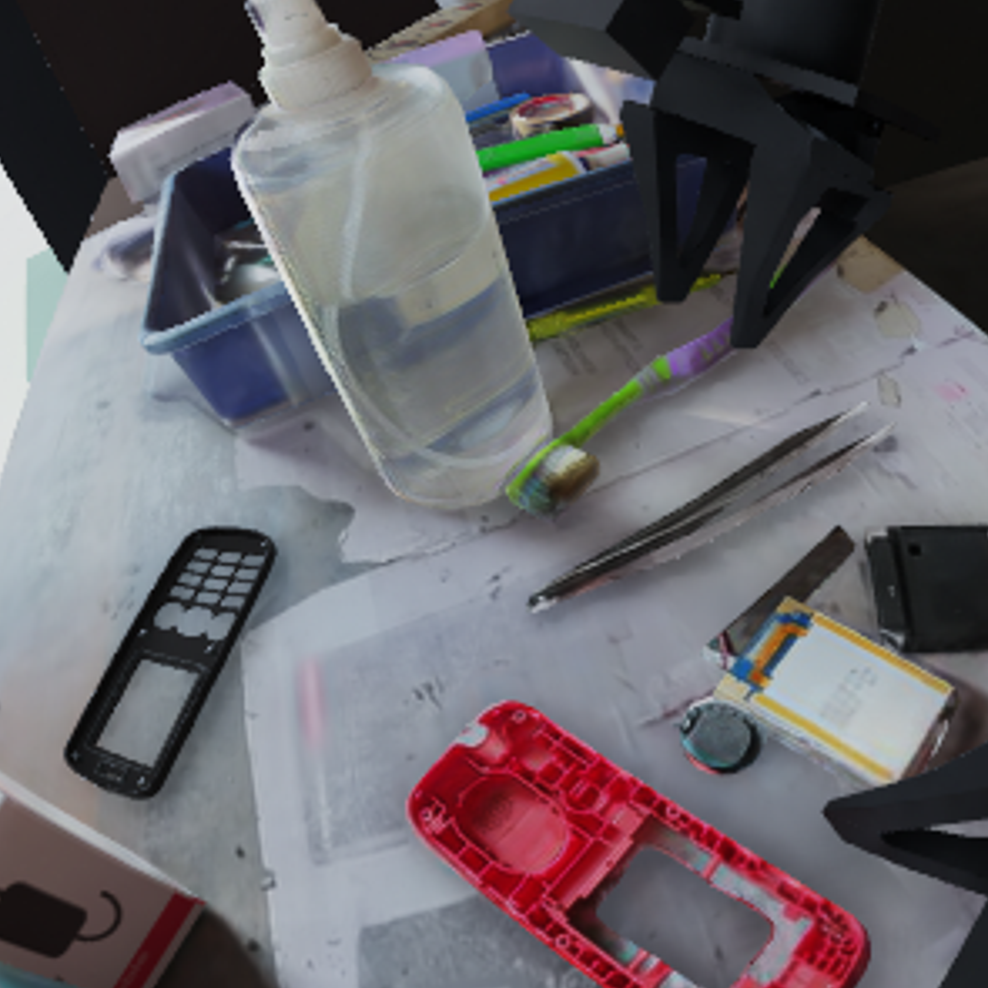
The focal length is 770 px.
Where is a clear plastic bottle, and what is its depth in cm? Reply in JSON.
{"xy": [390, 199], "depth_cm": 20.2}
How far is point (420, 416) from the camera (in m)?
0.250
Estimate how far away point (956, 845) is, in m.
0.118
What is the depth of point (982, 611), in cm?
17.3
